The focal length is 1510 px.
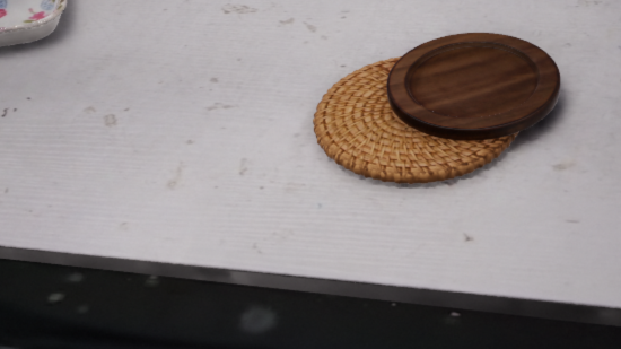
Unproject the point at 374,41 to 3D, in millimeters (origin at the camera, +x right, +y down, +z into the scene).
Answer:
(36, -76, 859)

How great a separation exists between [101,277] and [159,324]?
0.047 metres

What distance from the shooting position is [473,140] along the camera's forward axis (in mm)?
763

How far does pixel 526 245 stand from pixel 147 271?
0.597 ft

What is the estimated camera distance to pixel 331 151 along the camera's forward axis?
30.31 inches

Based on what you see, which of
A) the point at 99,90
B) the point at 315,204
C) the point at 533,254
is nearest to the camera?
the point at 533,254

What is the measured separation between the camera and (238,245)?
728 millimetres

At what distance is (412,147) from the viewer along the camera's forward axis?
764 millimetres

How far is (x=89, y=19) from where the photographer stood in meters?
0.908

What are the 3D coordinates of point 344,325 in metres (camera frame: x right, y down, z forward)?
(0.015, 0.067, 0.672)

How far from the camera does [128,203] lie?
0.762 meters

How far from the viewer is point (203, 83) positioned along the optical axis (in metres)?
0.842

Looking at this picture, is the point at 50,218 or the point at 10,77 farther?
the point at 10,77

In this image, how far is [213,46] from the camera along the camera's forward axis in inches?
34.28

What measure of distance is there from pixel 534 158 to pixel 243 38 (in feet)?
0.666

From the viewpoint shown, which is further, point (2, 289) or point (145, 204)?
point (145, 204)

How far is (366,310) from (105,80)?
25.2cm
